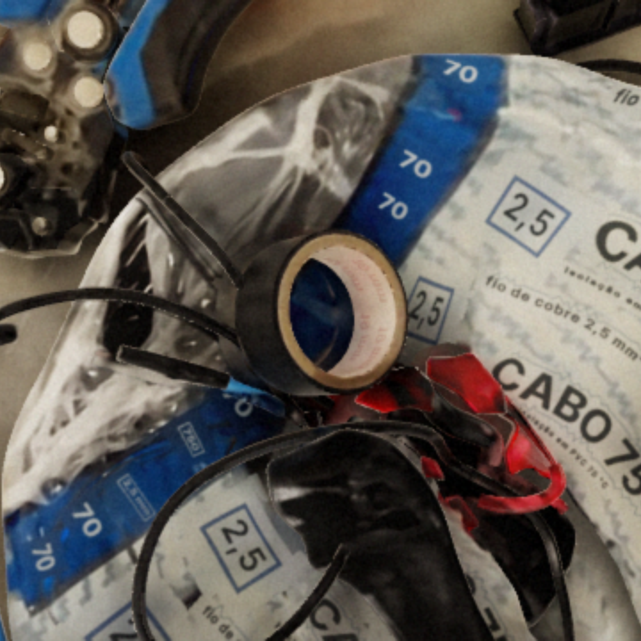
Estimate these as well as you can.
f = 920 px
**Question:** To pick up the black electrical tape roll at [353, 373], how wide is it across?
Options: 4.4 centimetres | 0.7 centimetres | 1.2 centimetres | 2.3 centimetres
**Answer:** 4.4 centimetres

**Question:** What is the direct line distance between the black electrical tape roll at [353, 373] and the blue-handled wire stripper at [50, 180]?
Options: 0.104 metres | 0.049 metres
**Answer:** 0.104 metres

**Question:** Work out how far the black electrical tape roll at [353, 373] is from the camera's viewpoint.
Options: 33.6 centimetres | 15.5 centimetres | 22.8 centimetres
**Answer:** 22.8 centimetres

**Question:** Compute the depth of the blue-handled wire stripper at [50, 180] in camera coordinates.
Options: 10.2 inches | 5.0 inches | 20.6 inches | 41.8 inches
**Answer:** 10.2 inches

